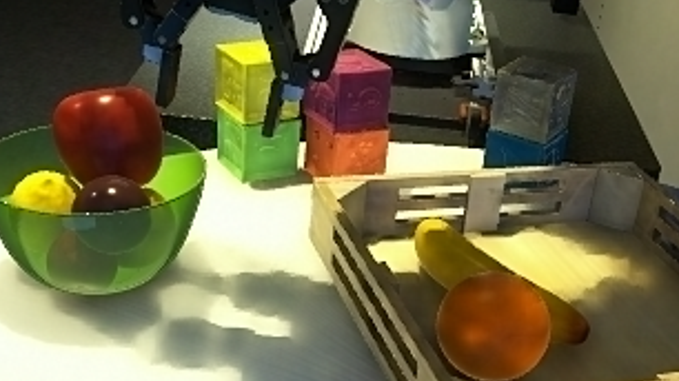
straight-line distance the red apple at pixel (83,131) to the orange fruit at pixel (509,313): 308 millimeters
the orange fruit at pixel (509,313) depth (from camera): 600 millimeters
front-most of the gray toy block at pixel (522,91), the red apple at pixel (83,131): the red apple
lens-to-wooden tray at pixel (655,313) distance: 729 millimeters
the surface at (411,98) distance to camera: 1180 millimeters
